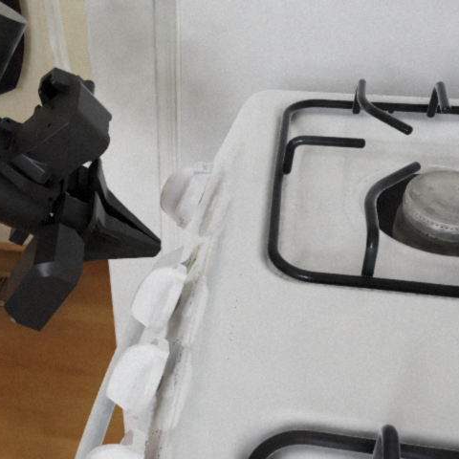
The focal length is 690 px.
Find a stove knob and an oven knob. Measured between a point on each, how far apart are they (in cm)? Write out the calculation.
Stove knob: at (139, 378), depth ~ 41.2 cm
Oven knob: at (189, 189), depth ~ 55.4 cm
Difference in the image plane ~ 12.7 cm
Depth difference = 55.4 - 41.2 = 14.2 cm
Total distance = sqrt(difference in the image plane**2 + depth difference**2) = sqrt(12.7**2 + 14.2**2) = 19.1 cm
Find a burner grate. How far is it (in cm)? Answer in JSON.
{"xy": [440, 290], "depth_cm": 38.5}
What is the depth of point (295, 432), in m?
0.31
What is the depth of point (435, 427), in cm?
31.3
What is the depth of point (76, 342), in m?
1.66
